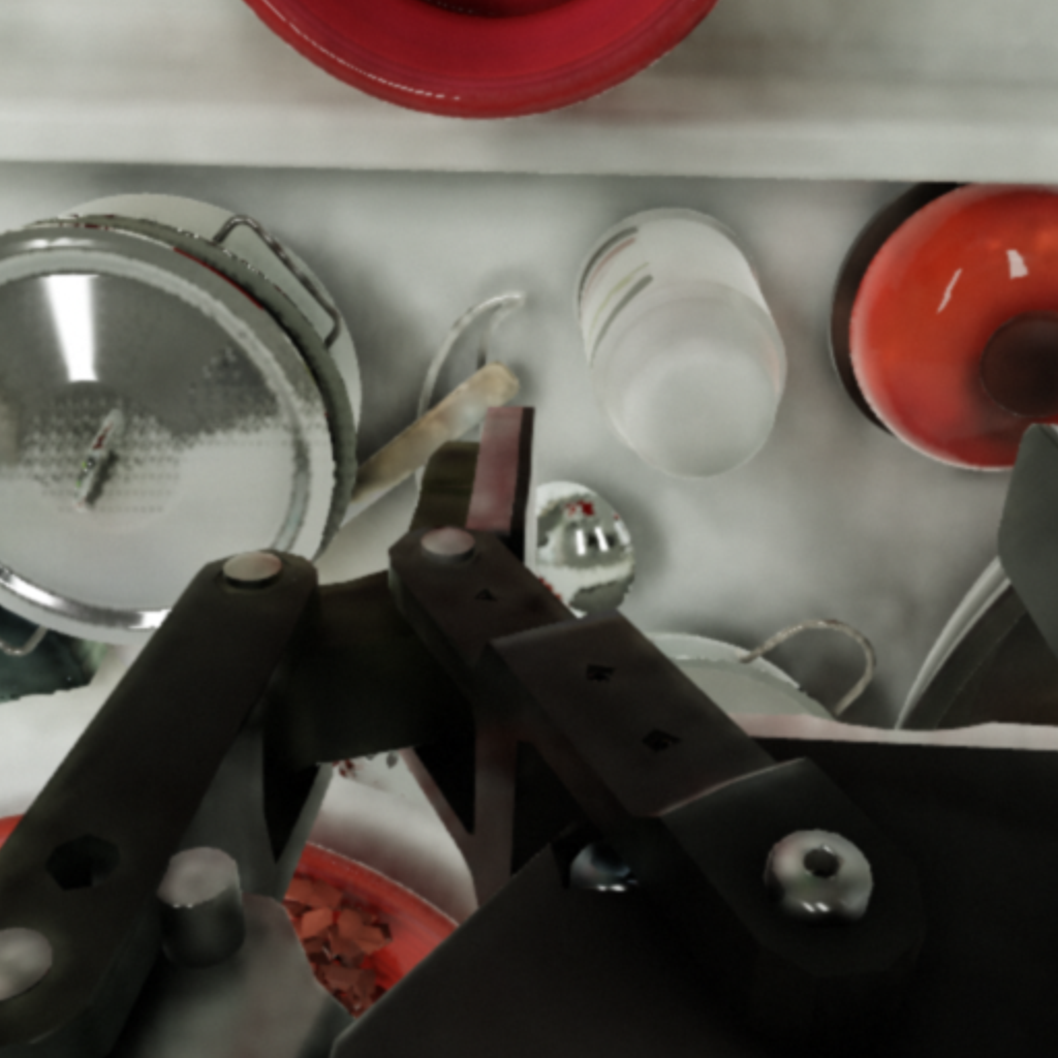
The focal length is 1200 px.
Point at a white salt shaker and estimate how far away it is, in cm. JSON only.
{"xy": [720, 350], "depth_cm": 21.9}
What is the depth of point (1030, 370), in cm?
25.0
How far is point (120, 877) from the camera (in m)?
0.082
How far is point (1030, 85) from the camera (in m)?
0.253
